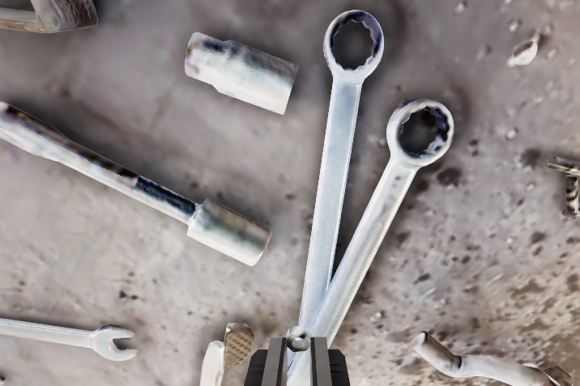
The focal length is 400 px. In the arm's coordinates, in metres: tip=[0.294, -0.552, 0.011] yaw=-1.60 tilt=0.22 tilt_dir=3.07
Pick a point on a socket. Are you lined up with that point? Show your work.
Socket: at (255, 82)
Where the gripper would land: (301, 271)
Offset right in the image ≈ -0.016 m
Offset up in the image ≈ 0.104 m
Image right, in the arm's axes = (cos(yaw), sin(yaw)) = (cos(-1.60), sin(-1.60)) = (-0.029, -1.000)
Image up, in the arm's axes = (-sin(yaw), cos(yaw)) = (1.000, -0.029)
Move = offset right * image right + offset up * image up = -0.016 * (-0.029, -1.000) + 0.104 * (1.000, -0.029) = (0.104, 0.013) m
Target = tip + move = (0.294, -0.552) + (0.104, 0.013) = (0.398, -0.539) m
Distance to move = sqrt(0.104^2 + 0.013^2) = 0.105 m
Lined up (within 0.02 m)? 0.105 >= 0.02, so no
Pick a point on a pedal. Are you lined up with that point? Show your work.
Pedal: at (212, 362)
Where the gripper would land: (301, 271)
Offset right in the image ≈ -0.054 m
Offset up in the image ≈ -0.060 m
Image right, in the arm's axes = (cos(yaw), sin(yaw)) = (cos(-1.60), sin(-1.60)) = (-0.029, -1.000)
Image up, in the arm's axes = (-sin(yaw), cos(yaw)) = (1.000, -0.029)
Move = offset right * image right + offset up * image up = -0.054 * (-0.029, -1.000) + (-0.060) * (1.000, -0.029) = (-0.058, 0.056) m
Target = tip + move = (0.294, -0.552) + (-0.058, 0.056) = (0.236, -0.496) m
Distance to move = sqrt((-0.058)^2 + 0.056^2) = 0.081 m
Lined up (within 0.02 m)? 0.081 >= 0.02, so no
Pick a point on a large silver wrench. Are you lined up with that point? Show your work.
Large silver wrench: at (326, 239)
Where the gripper would land: (301, 271)
Offset right in the image ≈ 0.013 m
Offset up in the image ≈ 0.024 m
Image right, in the arm's axes = (cos(yaw), sin(yaw)) = (cos(-1.60), sin(-1.60)) = (-0.029, -1.000)
Image up, in the arm's axes = (-sin(yaw), cos(yaw)) = (1.000, -0.029)
Move = offset right * image right + offset up * image up = 0.013 * (-0.029, -1.000) + 0.024 * (1.000, -0.029) = (0.024, -0.014) m
Target = tip + move = (0.294, -0.552) + (0.024, -0.014) = (0.318, -0.566) m
Distance to move = sqrt(0.024^2 + (-0.014)^2) = 0.028 m
Lined up (within 0.02 m)? 0.028 >= 0.02, so no
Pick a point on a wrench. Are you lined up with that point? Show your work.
Wrench: at (36, 331)
Where the gripper would land: (301, 271)
Offset right in the image ≈ -0.160 m
Offset up in the image ≈ -0.041 m
Image right, in the arm's axes = (cos(yaw), sin(yaw)) = (cos(-1.60), sin(-1.60)) = (-0.029, -1.000)
Image up, in the arm's axes = (-sin(yaw), cos(yaw)) = (1.000, -0.029)
Move = offset right * image right + offset up * image up = -0.160 * (-0.029, -1.000) + (-0.041) * (1.000, -0.029) = (-0.036, 0.161) m
Target = tip + move = (0.294, -0.552) + (-0.036, 0.161) = (0.258, -0.391) m
Distance to move = sqrt((-0.036)^2 + 0.161^2) = 0.165 m
Lined up (within 0.02 m)? 0.165 >= 0.02, so no
